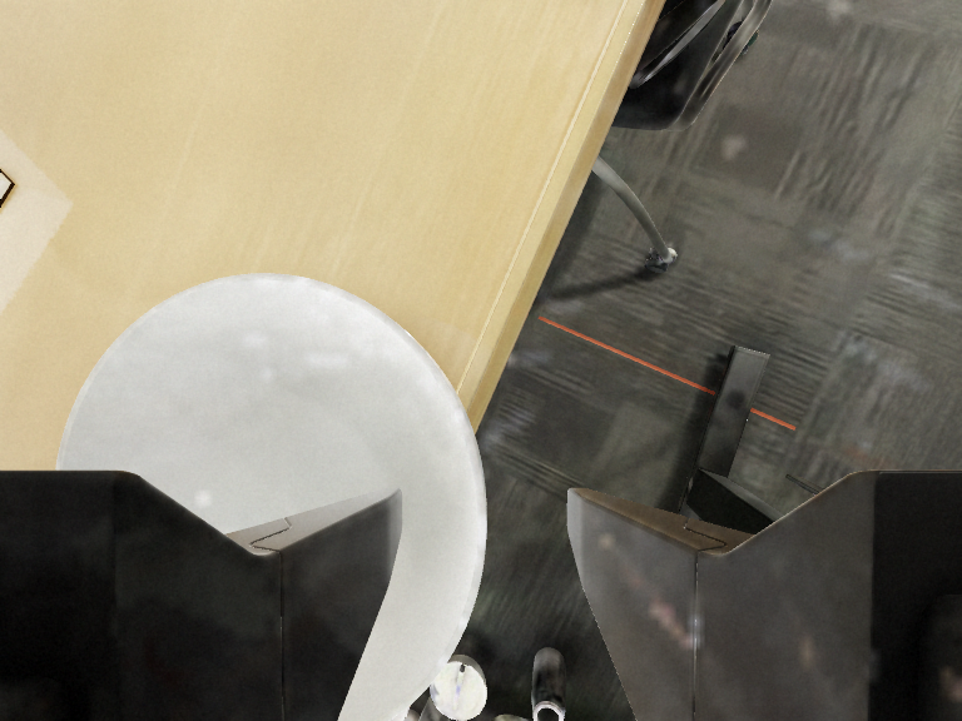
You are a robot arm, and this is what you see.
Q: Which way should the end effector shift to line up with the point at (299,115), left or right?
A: left
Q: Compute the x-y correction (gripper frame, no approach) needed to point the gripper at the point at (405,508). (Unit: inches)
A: left by 1.5, down by 1.6
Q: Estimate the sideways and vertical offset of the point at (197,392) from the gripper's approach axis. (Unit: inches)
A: left by 5.3, up by 0.7
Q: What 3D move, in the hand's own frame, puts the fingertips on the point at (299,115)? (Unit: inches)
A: left by 3.8, up by 6.4, forward by 5.0
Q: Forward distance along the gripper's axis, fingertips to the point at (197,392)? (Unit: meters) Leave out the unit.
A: 0.096
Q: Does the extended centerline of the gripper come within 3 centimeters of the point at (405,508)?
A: no
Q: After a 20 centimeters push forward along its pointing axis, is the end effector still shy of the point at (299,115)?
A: no
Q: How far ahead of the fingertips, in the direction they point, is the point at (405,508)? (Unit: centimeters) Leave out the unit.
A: 10.3
